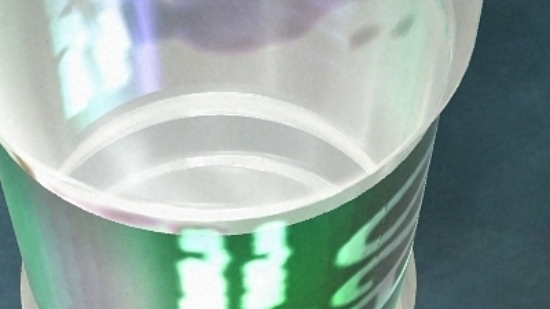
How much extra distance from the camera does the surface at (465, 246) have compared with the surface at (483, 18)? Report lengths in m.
0.06 m.
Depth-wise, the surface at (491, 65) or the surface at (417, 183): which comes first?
The surface at (417, 183).
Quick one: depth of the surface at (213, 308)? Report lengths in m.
0.16 m.
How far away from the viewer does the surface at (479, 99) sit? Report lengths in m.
0.24 m.
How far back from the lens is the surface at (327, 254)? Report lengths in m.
0.16 m.
